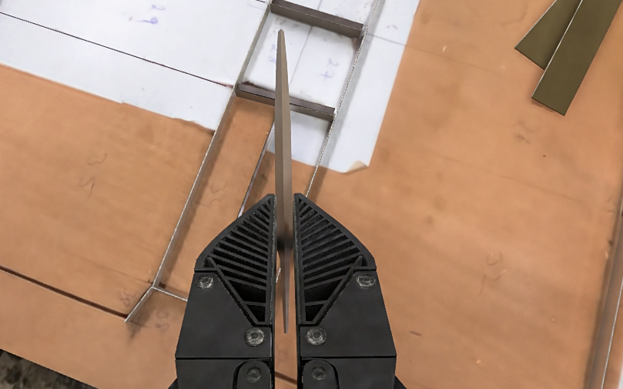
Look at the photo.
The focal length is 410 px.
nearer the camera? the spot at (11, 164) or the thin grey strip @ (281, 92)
In this photo, of the spot at (11, 164) and the thin grey strip @ (281, 92), the one closer to the camera is the thin grey strip @ (281, 92).
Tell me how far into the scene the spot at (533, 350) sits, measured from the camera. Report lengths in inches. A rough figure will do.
The range from the camera to the spot at (533, 350) is 10 in.
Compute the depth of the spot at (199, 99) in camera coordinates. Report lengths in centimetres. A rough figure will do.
The range from the camera to the spot at (199, 99) is 26 cm.
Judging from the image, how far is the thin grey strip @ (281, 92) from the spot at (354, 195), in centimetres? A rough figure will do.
The actual distance between the thin grey strip @ (281, 92) and the spot at (354, 195) is close to 9 cm.
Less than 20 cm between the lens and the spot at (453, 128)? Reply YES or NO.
NO.
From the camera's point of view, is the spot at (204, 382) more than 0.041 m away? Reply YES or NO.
YES.
